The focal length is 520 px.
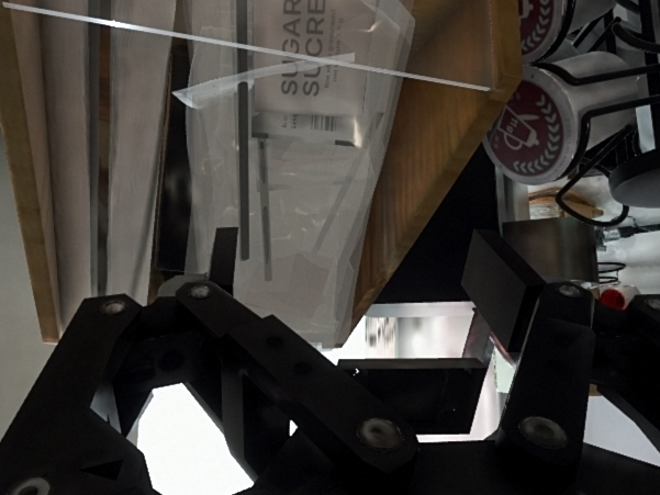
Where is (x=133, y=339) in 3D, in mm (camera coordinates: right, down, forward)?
(-42, 20, 105)

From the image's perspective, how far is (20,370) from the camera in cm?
66.8

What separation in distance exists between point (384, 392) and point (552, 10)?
18.8cm

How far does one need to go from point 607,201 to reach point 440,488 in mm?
1420

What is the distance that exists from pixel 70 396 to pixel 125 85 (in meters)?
0.138

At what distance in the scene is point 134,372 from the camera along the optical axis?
4.35 inches

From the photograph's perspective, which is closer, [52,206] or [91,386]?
[91,386]

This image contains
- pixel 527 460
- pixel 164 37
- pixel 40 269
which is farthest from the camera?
pixel 40 269

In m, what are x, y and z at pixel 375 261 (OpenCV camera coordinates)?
(0.022, 0.008, 0.264)

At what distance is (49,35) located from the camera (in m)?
0.173

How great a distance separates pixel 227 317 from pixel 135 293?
0.162m

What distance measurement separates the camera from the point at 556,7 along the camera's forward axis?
0.223 meters

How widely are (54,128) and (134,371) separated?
0.126 m

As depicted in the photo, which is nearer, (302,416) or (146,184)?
(302,416)

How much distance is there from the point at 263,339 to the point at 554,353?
54 millimetres

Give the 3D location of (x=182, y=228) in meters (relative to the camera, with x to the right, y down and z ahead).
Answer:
(-0.081, -0.010, 0.279)

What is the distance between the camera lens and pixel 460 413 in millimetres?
114

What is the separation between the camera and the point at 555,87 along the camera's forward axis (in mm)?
205

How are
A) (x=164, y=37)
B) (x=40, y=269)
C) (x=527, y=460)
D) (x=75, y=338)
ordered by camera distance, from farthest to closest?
(x=40, y=269) > (x=164, y=37) > (x=75, y=338) > (x=527, y=460)

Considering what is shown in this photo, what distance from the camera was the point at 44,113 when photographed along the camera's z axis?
188 millimetres

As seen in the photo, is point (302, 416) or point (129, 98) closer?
point (302, 416)

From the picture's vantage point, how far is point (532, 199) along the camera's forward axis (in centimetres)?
127.8

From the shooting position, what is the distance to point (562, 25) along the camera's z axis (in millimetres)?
227
